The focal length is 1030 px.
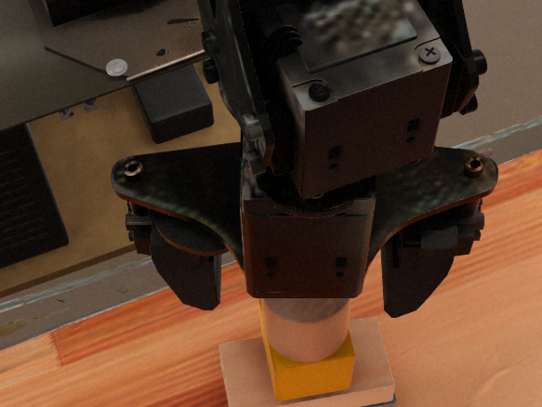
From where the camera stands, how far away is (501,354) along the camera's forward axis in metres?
0.42

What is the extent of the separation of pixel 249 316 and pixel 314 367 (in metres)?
0.09

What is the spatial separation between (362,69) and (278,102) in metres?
0.02

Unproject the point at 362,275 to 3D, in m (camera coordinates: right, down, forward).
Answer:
(0.022, 0.017, 0.249)

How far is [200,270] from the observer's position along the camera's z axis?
0.30 meters

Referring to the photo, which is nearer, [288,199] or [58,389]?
[288,199]

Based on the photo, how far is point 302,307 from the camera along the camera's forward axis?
1.055 ft

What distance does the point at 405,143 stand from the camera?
0.21 metres

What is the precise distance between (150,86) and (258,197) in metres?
0.72

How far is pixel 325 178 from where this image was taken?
0.21m

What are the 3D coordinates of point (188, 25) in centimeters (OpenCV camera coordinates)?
(-3.9, -8.3, 47.9)

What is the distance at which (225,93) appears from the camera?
0.22 m

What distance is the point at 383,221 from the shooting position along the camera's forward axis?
265 mm

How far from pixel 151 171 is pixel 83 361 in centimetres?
17.6

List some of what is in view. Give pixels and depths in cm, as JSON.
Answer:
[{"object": "yellow block", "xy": [306, 374], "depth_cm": 35.1}, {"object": "light wooden block", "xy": [372, 359], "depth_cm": 37.6}]

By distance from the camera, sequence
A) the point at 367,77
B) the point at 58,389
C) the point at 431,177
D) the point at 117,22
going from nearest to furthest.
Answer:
the point at 367,77
the point at 431,177
the point at 58,389
the point at 117,22

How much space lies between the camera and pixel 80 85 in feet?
1.53
